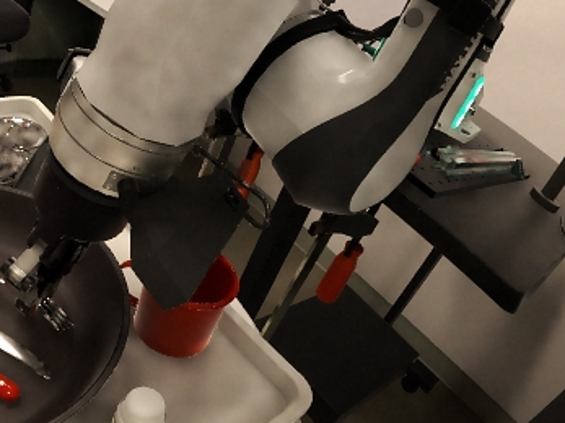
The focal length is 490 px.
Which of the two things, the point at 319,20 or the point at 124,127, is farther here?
the point at 319,20

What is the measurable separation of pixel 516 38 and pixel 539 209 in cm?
98.7

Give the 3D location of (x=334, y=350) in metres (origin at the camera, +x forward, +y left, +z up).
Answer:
(1.323, -0.147, -0.386)

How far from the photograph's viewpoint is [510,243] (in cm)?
49.3

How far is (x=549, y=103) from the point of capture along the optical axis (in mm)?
1377

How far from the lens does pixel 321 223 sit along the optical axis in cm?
49.9

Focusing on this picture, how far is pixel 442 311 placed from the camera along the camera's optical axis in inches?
67.77

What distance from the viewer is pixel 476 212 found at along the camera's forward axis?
0.522 m

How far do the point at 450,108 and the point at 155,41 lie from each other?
452 millimetres

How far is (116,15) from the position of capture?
0.782 ft

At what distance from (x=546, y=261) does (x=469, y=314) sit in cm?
124.4

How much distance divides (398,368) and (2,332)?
3.958 feet

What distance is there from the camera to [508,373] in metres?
1.566

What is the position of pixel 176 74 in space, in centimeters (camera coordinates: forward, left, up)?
(24.2, 5.3, 7.1)

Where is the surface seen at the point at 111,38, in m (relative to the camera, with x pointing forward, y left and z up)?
(0.243, 0.090, 0.095)

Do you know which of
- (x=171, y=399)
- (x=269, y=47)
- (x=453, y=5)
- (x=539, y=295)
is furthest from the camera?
(x=539, y=295)

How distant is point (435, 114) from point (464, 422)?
164.5 centimetres

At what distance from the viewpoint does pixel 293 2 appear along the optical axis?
24.9 cm

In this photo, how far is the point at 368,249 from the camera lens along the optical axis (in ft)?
6.223

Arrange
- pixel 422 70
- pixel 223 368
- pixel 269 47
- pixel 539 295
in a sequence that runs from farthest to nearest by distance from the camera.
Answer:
pixel 539 295 > pixel 223 368 > pixel 269 47 > pixel 422 70

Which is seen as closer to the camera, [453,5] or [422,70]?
[453,5]

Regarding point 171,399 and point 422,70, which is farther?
point 171,399

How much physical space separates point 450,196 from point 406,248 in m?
1.302
